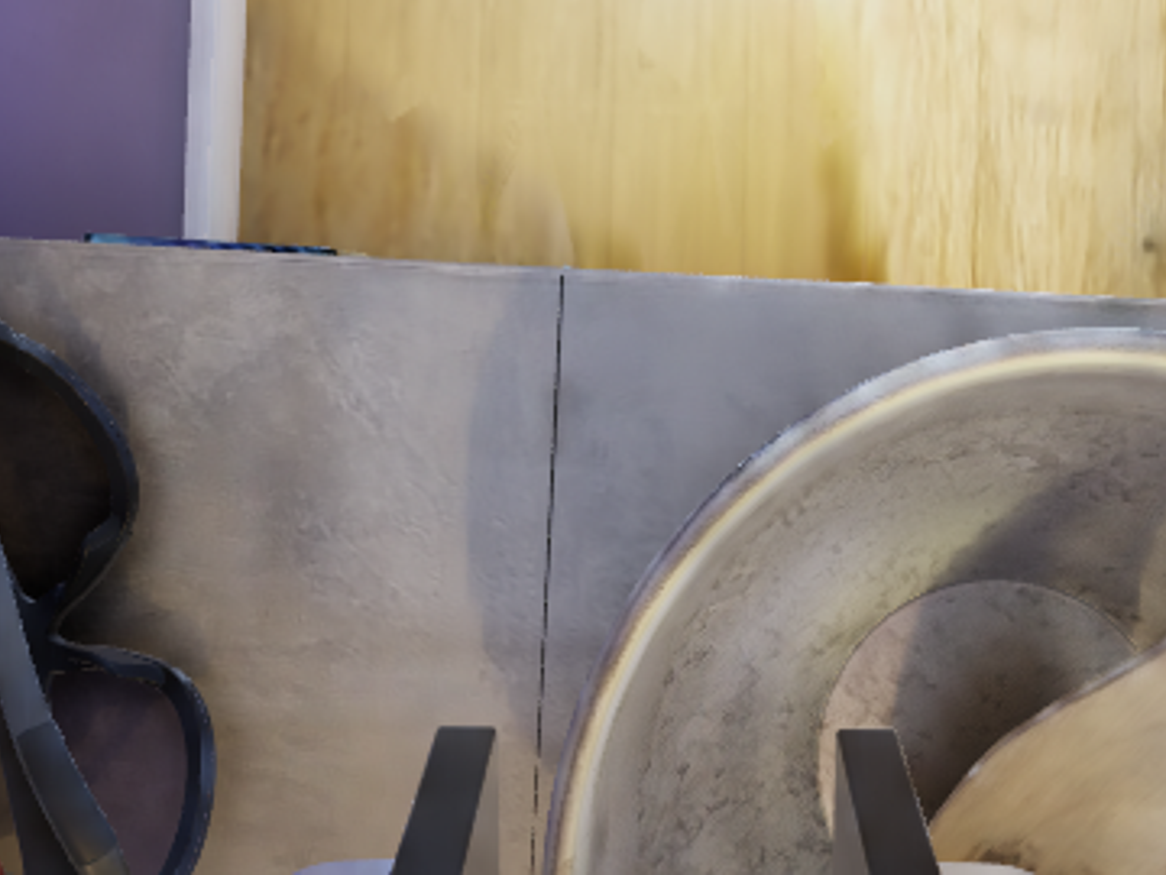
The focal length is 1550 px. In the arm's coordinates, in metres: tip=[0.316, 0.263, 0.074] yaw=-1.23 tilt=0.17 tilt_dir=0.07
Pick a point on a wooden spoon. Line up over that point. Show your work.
Wooden spoon: pixel (1112, 740)
Where the gripper would land: (643, 644)
Offset right in the picture ≈ 0.094 m
Offset up in the picture ≈ -0.027 m
Picture right, in the arm's axes = (cos(yaw), sin(yaw)) = (cos(-1.23), sin(-1.23)) = (0.334, -0.942)
Picture up, in the arm's axes = (-sin(yaw), cos(yaw)) = (0.942, 0.334)
Move = offset right × picture right + offset up × picture up = 0.094 × (0.334, -0.942) + (-0.027) × (0.942, 0.334) = (0.006, -0.098) m
New position = tip + move = (0.316, 0.263) + (0.006, -0.098) = (0.322, 0.165) m
Distance to move = √(0.006² + (-0.098)²) = 0.098 m
Lined up before the move (within 0.02 m)? 0.098 ≥ 0.02, so no
